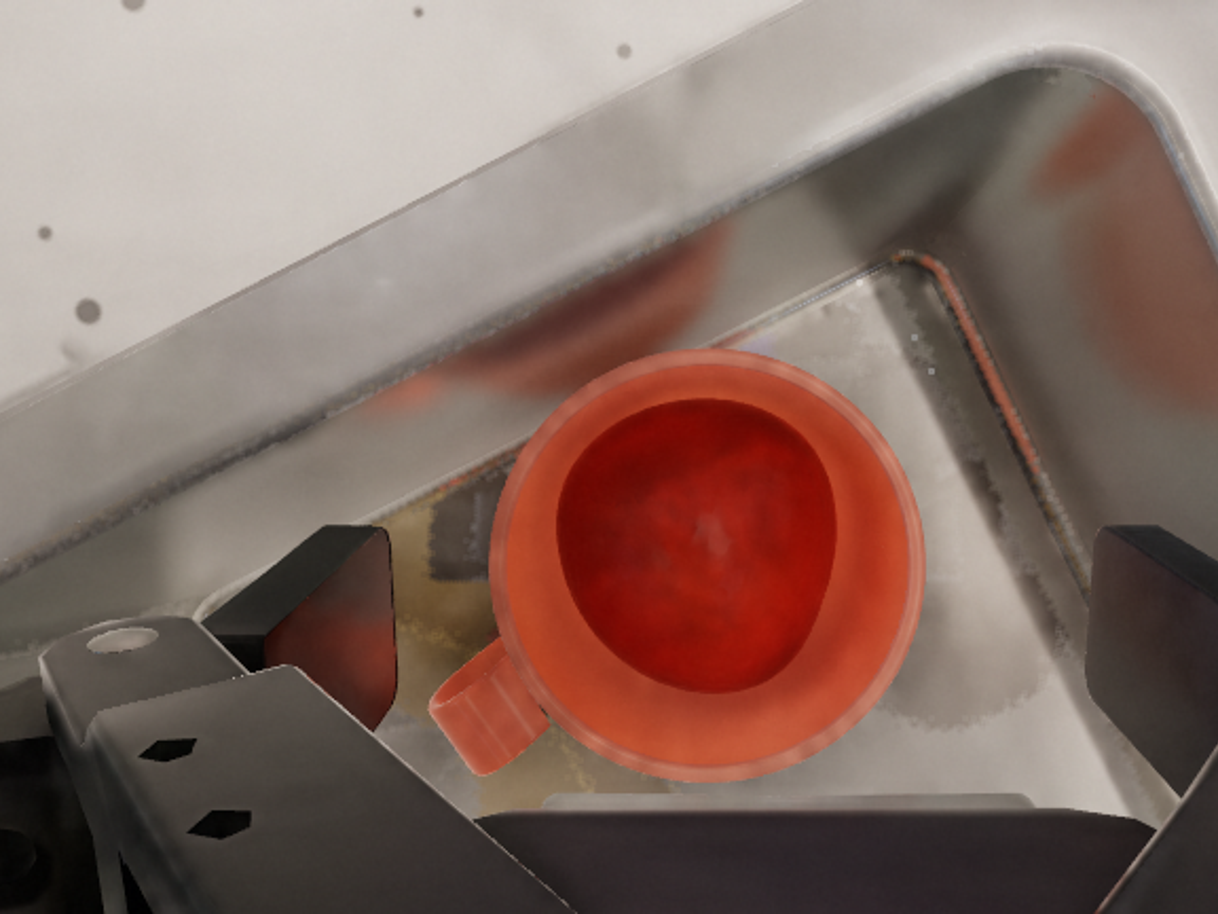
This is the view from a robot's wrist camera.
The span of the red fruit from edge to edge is 4 cm.
